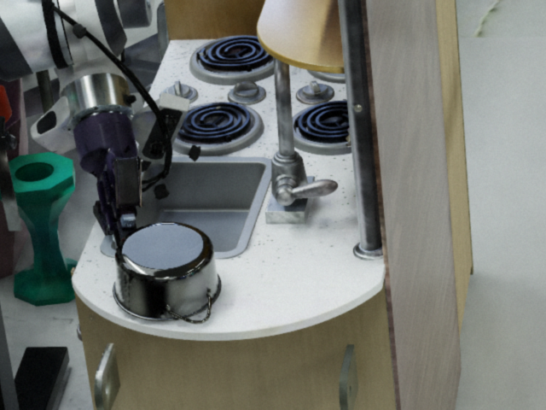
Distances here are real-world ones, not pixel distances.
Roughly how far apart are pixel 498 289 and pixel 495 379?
25.6cm

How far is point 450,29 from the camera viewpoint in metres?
3.720

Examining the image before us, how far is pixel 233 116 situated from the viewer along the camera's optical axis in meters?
3.340

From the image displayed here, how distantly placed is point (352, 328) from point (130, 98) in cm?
39.8

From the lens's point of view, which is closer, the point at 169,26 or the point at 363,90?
the point at 363,90

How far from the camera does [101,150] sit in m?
3.057

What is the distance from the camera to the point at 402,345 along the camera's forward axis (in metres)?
3.110

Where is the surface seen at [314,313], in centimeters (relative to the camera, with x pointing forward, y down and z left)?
(290.9, 12.7, -4.9)

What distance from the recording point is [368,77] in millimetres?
2864

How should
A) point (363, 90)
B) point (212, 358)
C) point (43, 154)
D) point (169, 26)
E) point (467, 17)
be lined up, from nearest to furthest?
point (363, 90), point (212, 358), point (169, 26), point (43, 154), point (467, 17)

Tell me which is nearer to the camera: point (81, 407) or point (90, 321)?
point (90, 321)

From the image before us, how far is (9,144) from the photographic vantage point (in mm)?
3207

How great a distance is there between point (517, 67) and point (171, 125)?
168.2 centimetres

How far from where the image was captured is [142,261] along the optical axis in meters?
2.915

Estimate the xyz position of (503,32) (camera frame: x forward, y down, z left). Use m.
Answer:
(4.786, -0.334, -0.446)

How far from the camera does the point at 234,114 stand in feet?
10.944

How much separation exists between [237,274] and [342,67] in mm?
289
